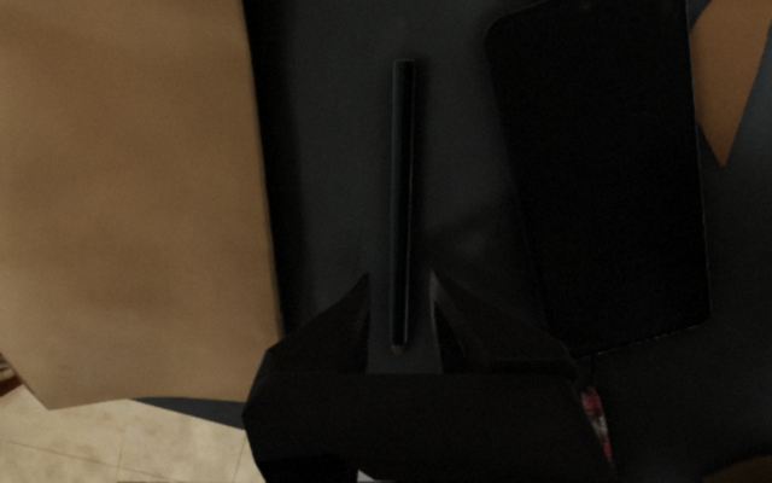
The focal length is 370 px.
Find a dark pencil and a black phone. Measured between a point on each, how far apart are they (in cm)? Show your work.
Dark pencil: pixel (402, 153), depth ~ 16.1 cm
Black phone: pixel (620, 225), depth ~ 16.9 cm
Offset across the image ~ 10.6 cm
Depth offset = 16.9 - 16.1 = 0.8 cm
Distance = sqrt(offset across the image**2 + depth offset**2) = sqrt(10.6**2 + 0.8**2) = 10.6 cm
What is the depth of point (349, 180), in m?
0.17
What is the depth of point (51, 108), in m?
0.15
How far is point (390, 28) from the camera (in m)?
0.15
